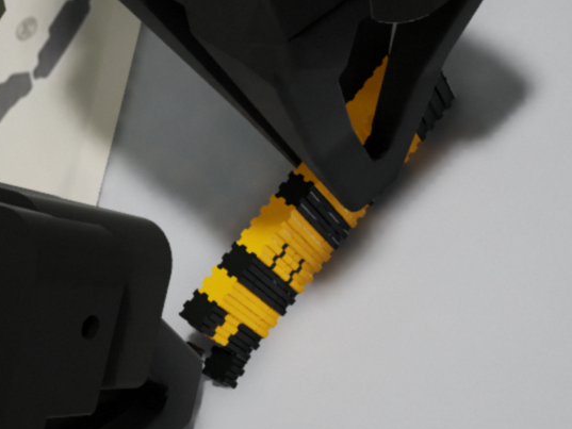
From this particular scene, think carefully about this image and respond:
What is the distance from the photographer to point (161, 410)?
18.2cm

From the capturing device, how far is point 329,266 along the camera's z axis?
0.215m

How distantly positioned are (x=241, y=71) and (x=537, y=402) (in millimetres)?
88

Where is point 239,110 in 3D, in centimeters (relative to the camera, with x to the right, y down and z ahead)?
(-0.9, -2.1, 18.8)

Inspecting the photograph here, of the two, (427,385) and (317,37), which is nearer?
(317,37)

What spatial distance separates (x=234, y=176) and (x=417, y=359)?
6.8 cm

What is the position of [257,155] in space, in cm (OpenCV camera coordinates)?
(-0.7, -1.4, 23.6)

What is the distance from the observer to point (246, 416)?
208 millimetres

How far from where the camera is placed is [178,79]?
257mm

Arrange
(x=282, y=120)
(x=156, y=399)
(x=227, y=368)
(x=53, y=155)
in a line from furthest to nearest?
(x=53, y=155), (x=227, y=368), (x=156, y=399), (x=282, y=120)

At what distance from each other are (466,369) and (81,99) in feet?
0.444

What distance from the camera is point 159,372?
0.581ft

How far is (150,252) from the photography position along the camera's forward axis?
11.0 cm

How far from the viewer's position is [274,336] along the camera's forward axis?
0.213 m

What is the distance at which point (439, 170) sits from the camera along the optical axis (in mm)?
213

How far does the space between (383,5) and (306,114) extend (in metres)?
0.047

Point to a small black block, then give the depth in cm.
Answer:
[227, 366], 20.8 cm

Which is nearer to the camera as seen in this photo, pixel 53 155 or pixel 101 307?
pixel 101 307
